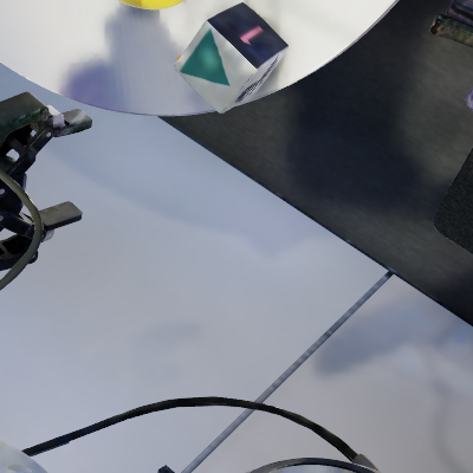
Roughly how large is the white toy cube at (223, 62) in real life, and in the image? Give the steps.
True size ≈ 10.7 cm
Endpoints: (196, 91), (265, 21)
Apparent size = √((265 - 196)² + (91 - 21)²) = 98 px
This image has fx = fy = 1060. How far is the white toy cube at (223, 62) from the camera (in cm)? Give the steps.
Distance from the camera = focal length · true size / apparent size = 1060 · 10.7 / 98 = 115.7 cm
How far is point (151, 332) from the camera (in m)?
1.843
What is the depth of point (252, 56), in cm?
111.6
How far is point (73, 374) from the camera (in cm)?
173.8
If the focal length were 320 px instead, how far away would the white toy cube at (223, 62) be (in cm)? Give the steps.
Distance from the camera = focal length · true size / apparent size = 320 · 10.7 / 98 = 34.9 cm
